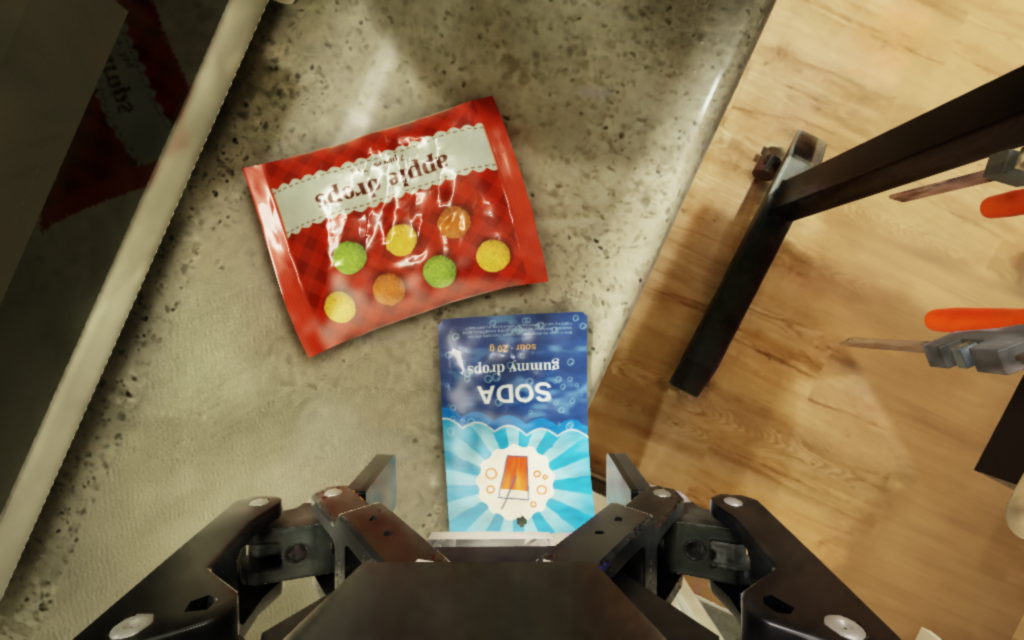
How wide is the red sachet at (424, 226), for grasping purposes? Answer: That'd be about 3.8 inches.
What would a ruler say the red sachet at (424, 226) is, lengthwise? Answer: I'd say 5.4 inches.
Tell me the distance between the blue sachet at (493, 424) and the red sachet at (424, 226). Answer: Close to 4.3 inches.
